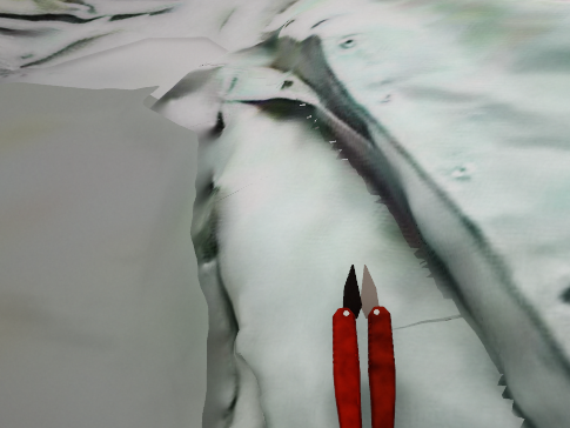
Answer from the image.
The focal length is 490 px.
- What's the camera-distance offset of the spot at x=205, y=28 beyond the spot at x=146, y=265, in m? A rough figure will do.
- 0.39 metres
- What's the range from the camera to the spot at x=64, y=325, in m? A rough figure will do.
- 0.28 metres
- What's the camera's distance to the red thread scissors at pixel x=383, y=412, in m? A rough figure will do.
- 0.19 metres
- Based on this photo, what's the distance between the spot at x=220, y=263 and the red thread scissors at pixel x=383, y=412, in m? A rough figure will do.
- 0.13 metres
